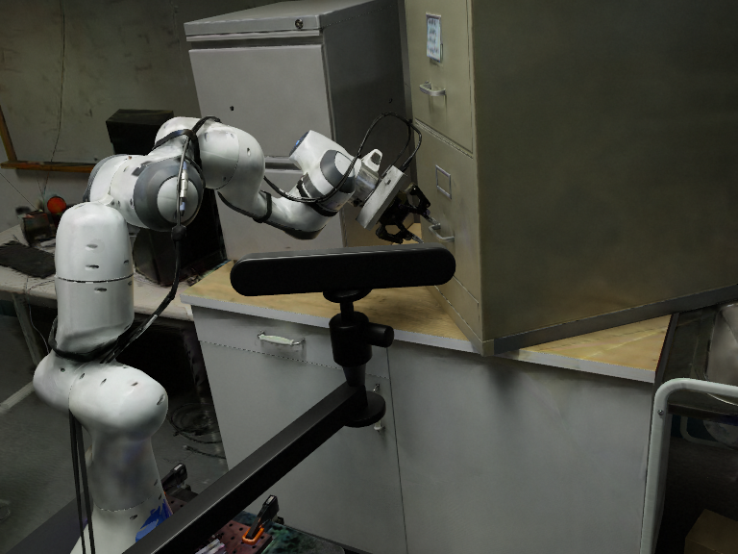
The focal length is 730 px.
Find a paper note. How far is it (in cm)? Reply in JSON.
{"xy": [434, 40], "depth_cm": 143.5}
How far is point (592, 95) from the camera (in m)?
1.370
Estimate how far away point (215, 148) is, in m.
1.155
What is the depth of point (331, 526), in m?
2.144
